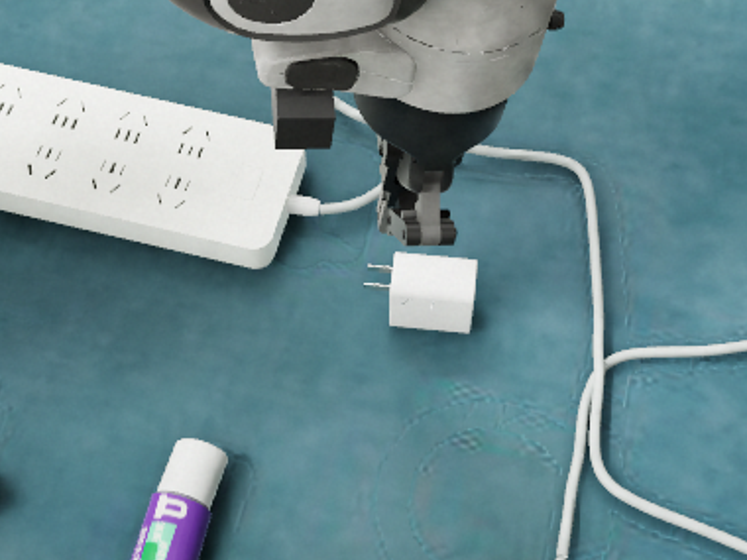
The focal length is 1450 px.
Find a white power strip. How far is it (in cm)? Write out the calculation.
Position in the image: (16, 120)
Opposite edges: (108, 235), (140, 96)
Span in pixels = √((140 − 108)² + (235 − 96)²) = 143 px
True span ≈ 9.5 cm
Depth = focal length × true span / span in pixels = 1450 × 9.5 / 143 = 96.3 cm
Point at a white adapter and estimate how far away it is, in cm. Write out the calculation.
Position in the image: (437, 305)
Opposite edges: (364, 286), (473, 296)
Span in pixels = √((473 − 364)² + (296 − 286)²) = 109 px
True span ≈ 6.7 cm
Depth = focal length × true span / span in pixels = 1450 × 6.7 / 109 = 89.1 cm
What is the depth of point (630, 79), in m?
1.020
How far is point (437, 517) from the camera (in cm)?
84.1
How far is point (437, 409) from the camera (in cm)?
87.6
